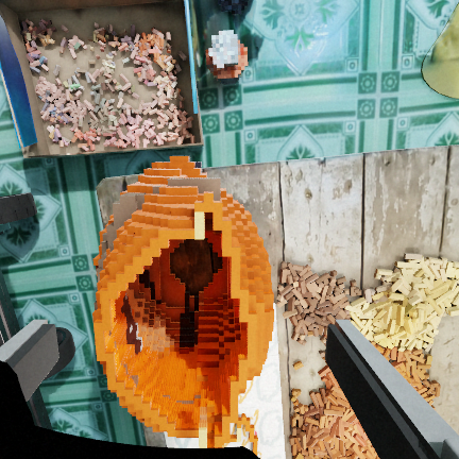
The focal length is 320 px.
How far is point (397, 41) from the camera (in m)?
0.618
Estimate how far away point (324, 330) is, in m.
0.420
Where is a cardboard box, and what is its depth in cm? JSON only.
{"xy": [19, 78], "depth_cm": 55.1}
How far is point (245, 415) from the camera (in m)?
0.448
